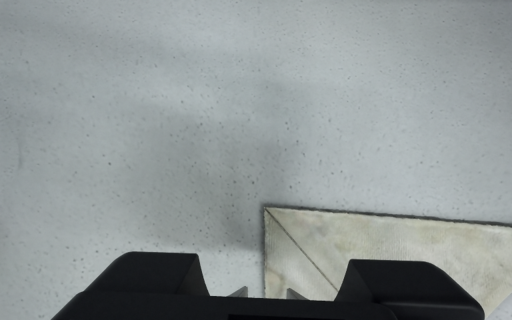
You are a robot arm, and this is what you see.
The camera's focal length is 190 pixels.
how far left or right do the fingers have to go to be in line with the point at <315, 254>
(in metres)
My estimate is 0.043 m right.

Sideways and up-down adjustment to point the claw at the point at <115, 24> (metres)?
0.156 m left and 0.209 m up to line up with the point at <115, 24>.

Where is the point at <493, 268> left-right relative to the gripper fingers, and how far (metres)?
It comes to 0.205 m right.

